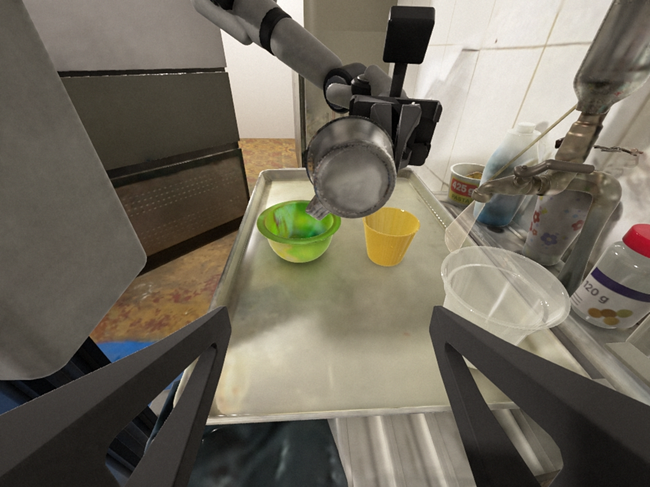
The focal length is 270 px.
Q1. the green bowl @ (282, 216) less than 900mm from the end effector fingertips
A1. Yep

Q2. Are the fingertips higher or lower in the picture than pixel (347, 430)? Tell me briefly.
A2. The fingertips are higher in the picture.

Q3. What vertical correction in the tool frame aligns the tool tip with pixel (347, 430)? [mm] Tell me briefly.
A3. 222mm down relative to the gripper axis.

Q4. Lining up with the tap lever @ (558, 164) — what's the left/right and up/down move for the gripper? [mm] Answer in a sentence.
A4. Shift it 276mm right and 20mm up.

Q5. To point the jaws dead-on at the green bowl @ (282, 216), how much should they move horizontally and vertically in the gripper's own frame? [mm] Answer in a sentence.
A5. Move 84mm left and 96mm down.

